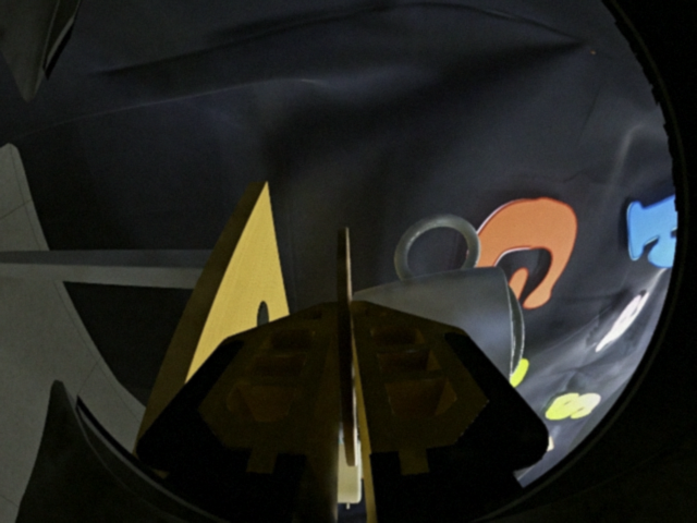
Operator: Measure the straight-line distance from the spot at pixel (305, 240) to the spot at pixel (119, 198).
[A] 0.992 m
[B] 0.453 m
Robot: [B] 0.453 m
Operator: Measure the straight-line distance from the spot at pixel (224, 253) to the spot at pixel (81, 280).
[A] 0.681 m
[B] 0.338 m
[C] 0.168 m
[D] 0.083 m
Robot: [B] 0.338 m
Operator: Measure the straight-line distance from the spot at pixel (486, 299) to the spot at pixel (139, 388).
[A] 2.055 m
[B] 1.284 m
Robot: [B] 1.284 m
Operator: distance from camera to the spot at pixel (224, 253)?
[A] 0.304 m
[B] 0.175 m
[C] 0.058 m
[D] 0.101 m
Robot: [A] 0.304 m
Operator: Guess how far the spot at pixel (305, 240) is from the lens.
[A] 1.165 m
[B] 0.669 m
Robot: [B] 0.669 m
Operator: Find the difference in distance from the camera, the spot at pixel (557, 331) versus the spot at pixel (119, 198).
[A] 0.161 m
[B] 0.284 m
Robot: [A] 0.161 m
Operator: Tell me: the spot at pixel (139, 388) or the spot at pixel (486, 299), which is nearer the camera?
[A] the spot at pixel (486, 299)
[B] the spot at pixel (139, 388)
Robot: [A] the spot at pixel (486, 299)
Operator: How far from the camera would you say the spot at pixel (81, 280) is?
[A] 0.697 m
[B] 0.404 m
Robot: [B] 0.404 m
